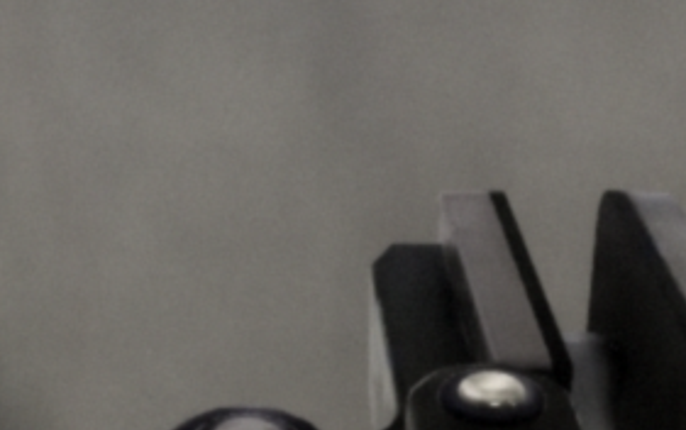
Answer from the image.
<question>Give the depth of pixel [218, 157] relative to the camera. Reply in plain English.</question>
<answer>The distance between the lens and pixel [218, 157] is 231 millimetres.</answer>
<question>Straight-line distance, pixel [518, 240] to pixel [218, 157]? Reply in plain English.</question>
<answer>The distance from pixel [518, 240] to pixel [218, 157] is 83 millimetres.</answer>
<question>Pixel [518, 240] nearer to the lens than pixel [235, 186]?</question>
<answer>yes</answer>
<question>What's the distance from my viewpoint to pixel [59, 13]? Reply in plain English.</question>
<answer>The scene depth at pixel [59, 13] is 220 millimetres.</answer>
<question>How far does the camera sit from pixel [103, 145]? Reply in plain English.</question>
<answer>Along the camera's viewing axis, pixel [103, 145] is 229 millimetres out.</answer>
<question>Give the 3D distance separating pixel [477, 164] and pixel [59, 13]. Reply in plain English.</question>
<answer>The actual distance between pixel [477, 164] and pixel [59, 13] is close to 60 millimetres.</answer>
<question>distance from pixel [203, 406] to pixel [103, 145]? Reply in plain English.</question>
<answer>Taking depth into account, pixel [203, 406] and pixel [103, 145] are 44 millimetres apart.</answer>
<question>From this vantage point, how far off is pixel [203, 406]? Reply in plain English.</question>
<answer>The photo places pixel [203, 406] at a depth of 249 millimetres.</answer>
